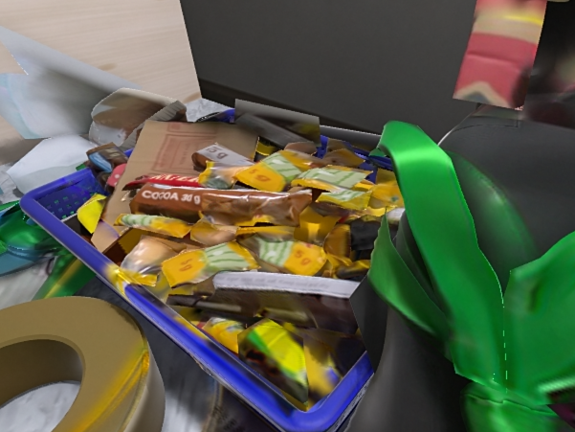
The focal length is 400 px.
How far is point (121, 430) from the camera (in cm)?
19.9
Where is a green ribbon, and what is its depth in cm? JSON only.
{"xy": [25, 236], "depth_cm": 36.8}
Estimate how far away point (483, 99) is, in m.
0.15
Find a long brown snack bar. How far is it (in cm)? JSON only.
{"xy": [254, 209], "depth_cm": 26.0}
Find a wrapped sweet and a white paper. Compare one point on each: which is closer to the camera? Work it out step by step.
Wrapped sweet: at (280, 254), depth ~ 26.2 cm
White paper: at (66, 92), depth ~ 48.1 cm
Comparison: 26.2 < 48.1
Closer: wrapped sweet
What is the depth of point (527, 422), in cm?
10.2
